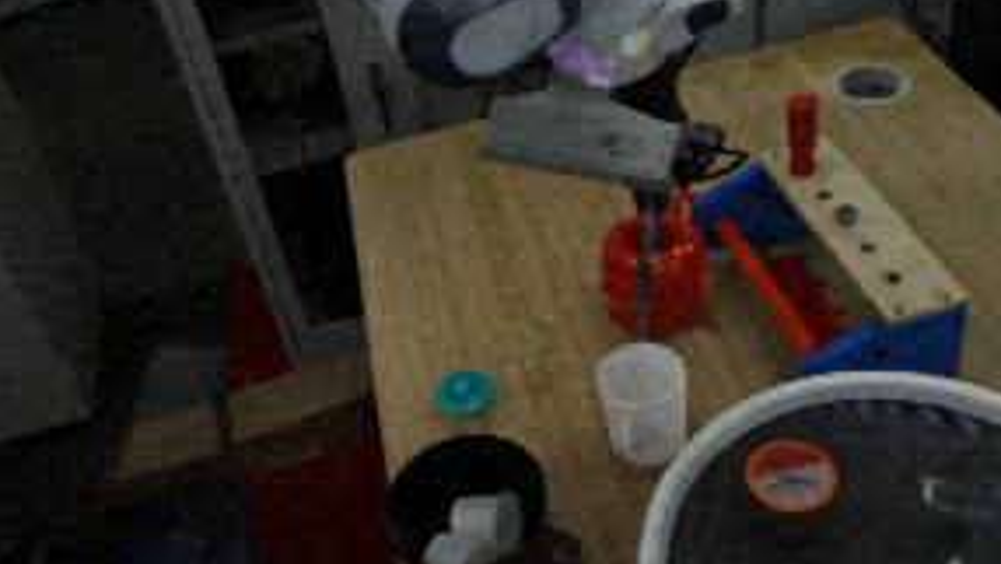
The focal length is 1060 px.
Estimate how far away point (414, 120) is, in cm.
189.4
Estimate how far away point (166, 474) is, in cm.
208.1
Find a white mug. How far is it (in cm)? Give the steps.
Position in the image: (656, 373)
Edges: (642, 343), (642, 465)
Apparent span = 465 − 343 = 122 px
True span ≈ 10.3 cm
Distance = focal length × true span / apparent span = 1060 × 10.3 / 122 = 89.5 cm
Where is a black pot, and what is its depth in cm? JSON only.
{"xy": [432, 506], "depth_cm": 88.5}
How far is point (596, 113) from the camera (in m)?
0.676
